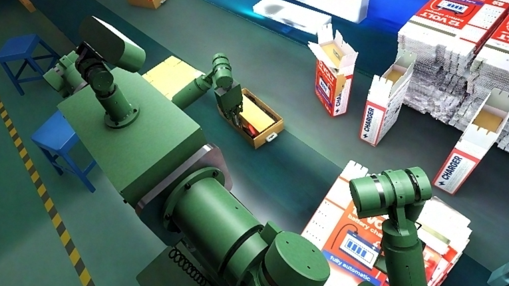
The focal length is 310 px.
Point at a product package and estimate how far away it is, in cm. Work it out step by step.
Pixel: (324, 72)
Edge pixels: (328, 24), (343, 113)
Apparent size = √((343 − 328)² + (113 − 24)²) = 90 px
True size ≈ 38.1 cm
Distance = focal length × true size ÷ apparent size = 310 × 38.1 ÷ 90 = 131.2 cm
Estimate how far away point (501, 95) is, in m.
0.89
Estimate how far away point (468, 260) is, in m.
0.92
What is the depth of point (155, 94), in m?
0.65
